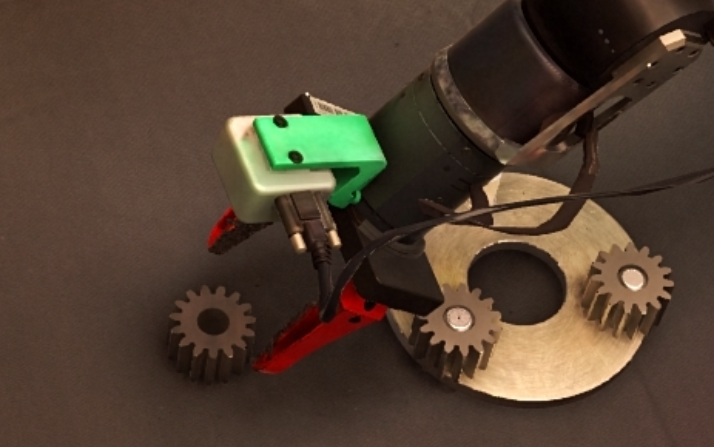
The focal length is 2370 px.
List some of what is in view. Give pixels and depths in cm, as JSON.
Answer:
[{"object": "gear", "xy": [477, 341], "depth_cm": 114.8}]

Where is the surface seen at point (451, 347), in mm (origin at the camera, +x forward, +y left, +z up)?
(1144, -45, -60)

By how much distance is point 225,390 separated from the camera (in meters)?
1.152

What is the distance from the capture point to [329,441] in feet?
3.751

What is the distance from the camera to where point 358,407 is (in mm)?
1156

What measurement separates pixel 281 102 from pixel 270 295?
122 mm

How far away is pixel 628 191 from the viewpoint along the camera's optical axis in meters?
0.966

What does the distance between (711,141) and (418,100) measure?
29.3cm

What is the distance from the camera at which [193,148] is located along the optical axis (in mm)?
1232

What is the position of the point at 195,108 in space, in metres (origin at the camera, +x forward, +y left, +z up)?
(1.246, 0.085, 0.060)

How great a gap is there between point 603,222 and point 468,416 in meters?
0.138

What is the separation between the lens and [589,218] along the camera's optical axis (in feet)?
4.037

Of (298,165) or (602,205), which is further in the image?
(602,205)

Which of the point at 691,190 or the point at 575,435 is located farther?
the point at 691,190

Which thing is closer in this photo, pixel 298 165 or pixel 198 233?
pixel 298 165

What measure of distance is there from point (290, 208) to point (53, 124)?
0.260 metres

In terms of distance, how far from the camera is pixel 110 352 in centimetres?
115.5

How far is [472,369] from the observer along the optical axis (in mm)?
1158
